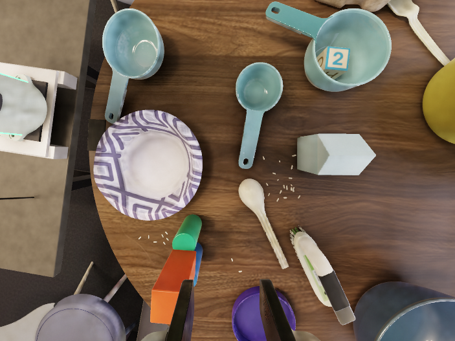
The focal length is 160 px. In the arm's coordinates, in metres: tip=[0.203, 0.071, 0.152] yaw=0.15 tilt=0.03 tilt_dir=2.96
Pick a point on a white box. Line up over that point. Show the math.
White box: pixel (312, 156)
Going straight down, the gripper lands at: (224, 206)
Gap right in the picture: about 0.113 m
Gap up in the picture: about 0.080 m
Picture right, in the arm's axes = (cos(yaw), sin(yaw)) = (cos(0.15), sin(0.15)) = (0.989, 0.149)
Picture up, in the arm's axes = (-sin(yaw), cos(yaw)) = (-0.149, 0.989)
Move = gap right * picture right + gap up * picture up = 0.113 * (0.989, 0.149) + 0.080 * (-0.149, 0.989) = (0.100, 0.096) m
Target = tip + move = (0.203, 0.071) + (0.100, 0.096) = (0.303, 0.167) m
Length of the move = sqrt(0.100^2 + 0.096^2) = 0.139 m
Lined up before moving (within 0.02 m)? 0.139 >= 0.02, so no
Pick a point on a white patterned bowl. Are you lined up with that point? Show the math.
White patterned bowl: pixel (162, 162)
Going straight down, the gripper lands at: (224, 206)
Gap right in the picture: about -0.097 m
Gap up in the picture: about 0.069 m
Picture right, in the arm's axes = (cos(yaw), sin(yaw)) = (cos(0.15), sin(0.15)) = (0.989, 0.149)
Picture up, in the arm's axes = (-sin(yaw), cos(yaw)) = (-0.149, 0.989)
Move = gap right * picture right + gap up * picture up = -0.097 * (0.989, 0.149) + 0.069 * (-0.149, 0.989) = (-0.106, 0.054) m
Target = tip + move = (0.203, 0.071) + (-0.106, 0.054) = (0.097, 0.125) m
Length of the move = sqrt((-0.106)^2 + 0.054^2) = 0.119 m
Lined up (within 0.02 m)? 0.119 >= 0.02, so no
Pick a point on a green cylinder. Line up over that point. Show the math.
Green cylinder: pixel (188, 231)
Going straight down, the gripper lands at: (224, 206)
Gap right in the picture: about -0.045 m
Gap up in the picture: about -0.013 m
Picture right, in the arm's axes = (cos(yaw), sin(yaw)) = (cos(0.15), sin(0.15)) = (0.989, 0.149)
Picture up, in the arm's axes = (-sin(yaw), cos(yaw)) = (-0.149, 0.989)
Move = gap right * picture right + gap up * picture up = -0.045 * (0.989, 0.149) + (-0.013) * (-0.149, 0.989) = (-0.043, -0.020) m
Target = tip + move = (0.203, 0.071) + (-0.043, -0.020) = (0.160, 0.051) m
Length of the move = sqrt((-0.043)^2 + (-0.020)^2) = 0.047 m
Lined up before moving (within 0.02 m)? 0.047 >= 0.02, so no
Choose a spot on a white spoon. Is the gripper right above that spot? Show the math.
White spoon: pixel (399, 8)
Going straight down, the gripper lands at: (224, 206)
Gap right in the picture: about 0.262 m
Gap up in the picture: about 0.301 m
Picture right, in the arm's axes = (cos(yaw), sin(yaw)) = (cos(0.15), sin(0.15)) = (0.989, 0.149)
Picture up, in the arm's axes = (-sin(yaw), cos(yaw)) = (-0.149, 0.989)
Move = gap right * picture right + gap up * picture up = 0.262 * (0.989, 0.149) + 0.301 * (-0.149, 0.989) = (0.214, 0.337) m
Target = tip + move = (0.203, 0.071) + (0.214, 0.337) = (0.417, 0.408) m
Length of the move = sqrt(0.214^2 + 0.337^2) = 0.399 m
Lined up (within 0.02 m)? 0.399 >= 0.02, so no
